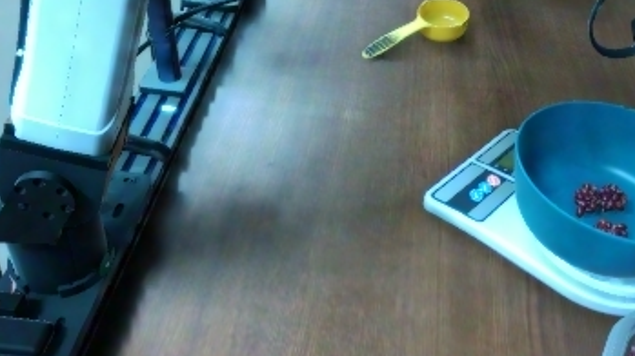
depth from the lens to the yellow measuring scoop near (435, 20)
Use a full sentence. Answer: The range from the camera to the yellow measuring scoop near (435, 20) is 85.5 cm.
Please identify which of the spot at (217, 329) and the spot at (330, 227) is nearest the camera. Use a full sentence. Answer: Between the spot at (330, 227) and the spot at (217, 329), the nearer to the camera turns out to be the spot at (217, 329).
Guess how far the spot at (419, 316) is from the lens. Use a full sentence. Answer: The distance from the camera to the spot at (419, 316) is 52.4 cm.
